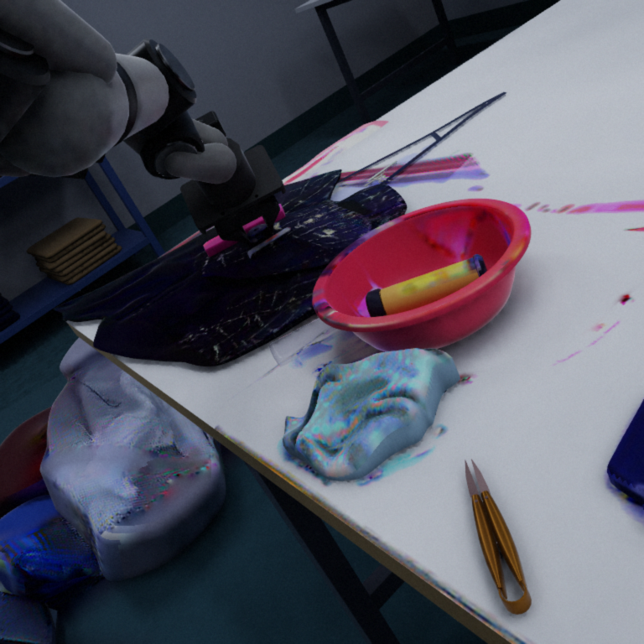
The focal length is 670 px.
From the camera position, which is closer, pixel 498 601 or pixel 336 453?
pixel 498 601

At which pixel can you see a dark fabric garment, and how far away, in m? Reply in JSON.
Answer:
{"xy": [273, 293], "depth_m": 0.702}

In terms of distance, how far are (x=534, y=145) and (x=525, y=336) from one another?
36.0 cm

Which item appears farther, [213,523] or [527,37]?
[213,523]

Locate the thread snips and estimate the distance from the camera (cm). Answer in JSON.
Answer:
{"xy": [495, 528], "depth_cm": 34.9}

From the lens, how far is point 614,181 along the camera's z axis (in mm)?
615

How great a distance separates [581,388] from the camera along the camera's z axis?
16.49 inches

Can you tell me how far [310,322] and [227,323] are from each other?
0.102 metres

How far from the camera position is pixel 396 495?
0.412m

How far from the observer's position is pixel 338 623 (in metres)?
1.288

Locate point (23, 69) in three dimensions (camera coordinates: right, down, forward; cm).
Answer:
(-13.2, -11.1, 29.5)

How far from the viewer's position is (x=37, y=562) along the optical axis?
1616 millimetres

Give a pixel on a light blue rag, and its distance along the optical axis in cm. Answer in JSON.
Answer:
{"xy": [379, 410], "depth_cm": 44.8}

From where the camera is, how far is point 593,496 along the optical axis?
13.83 inches

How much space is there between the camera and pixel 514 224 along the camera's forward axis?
0.518m

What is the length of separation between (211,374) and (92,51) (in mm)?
353

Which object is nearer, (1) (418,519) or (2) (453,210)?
(1) (418,519)

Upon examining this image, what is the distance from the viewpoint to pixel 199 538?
1658 mm

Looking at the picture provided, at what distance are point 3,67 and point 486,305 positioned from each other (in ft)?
1.139

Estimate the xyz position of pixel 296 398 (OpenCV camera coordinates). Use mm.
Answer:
(-21, 63, 547)
